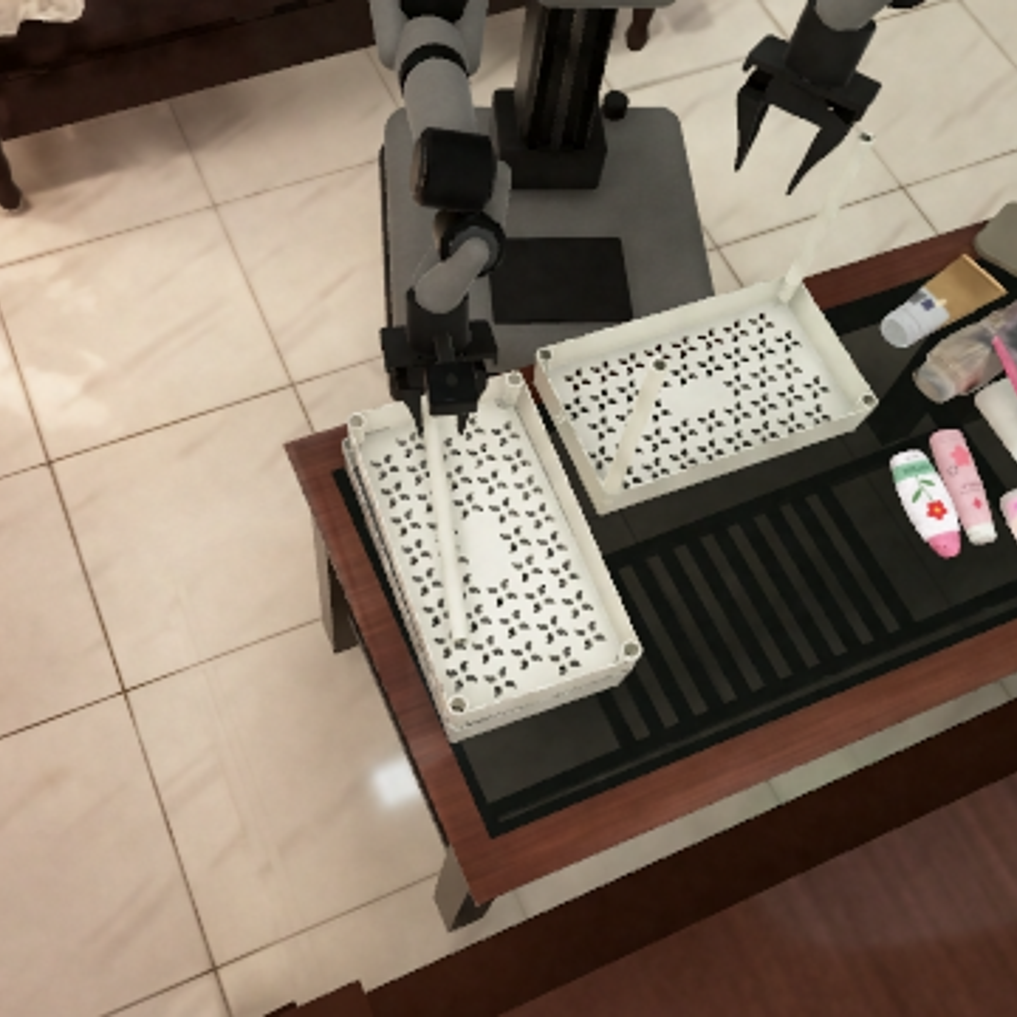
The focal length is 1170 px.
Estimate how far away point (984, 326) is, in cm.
132.8
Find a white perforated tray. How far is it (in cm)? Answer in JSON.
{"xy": [574, 436], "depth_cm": 121.6}
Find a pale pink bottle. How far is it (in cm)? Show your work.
Location: (978, 518)
Edges: (942, 429), (984, 542)
Size in the image = sqrt((984 - 942)**2 + (542 - 429)**2) = 121 px
Actual size ~ 13.2 cm
Distance = focal length * actual size / size in the image = 1170 * 13.2 / 121 = 127.6 cm
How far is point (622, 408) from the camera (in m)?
1.275
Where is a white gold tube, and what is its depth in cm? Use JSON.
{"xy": [942, 309], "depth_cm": 134.5}
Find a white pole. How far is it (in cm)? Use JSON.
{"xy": [433, 442], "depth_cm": 118.2}
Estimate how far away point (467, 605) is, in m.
1.121
